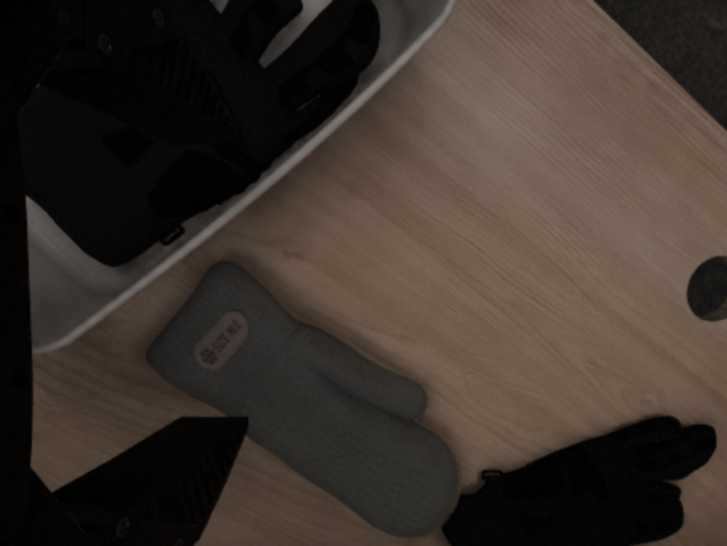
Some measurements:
Input: What's the range from the camera to the spot at pixel <717, 369>?
Output: I'd say 34.7cm.
Input: Is the grey mitten seen at <326, 379> farther from the camera than the spot at pixel <271, 545>, or is it the other way around?
Output: The spot at pixel <271, 545> is the more distant one.
Input: the spot at pixel <14, 319> vs the spot at pixel <135, 237>, which is further away
Output: The spot at pixel <135, 237> sits farther back.
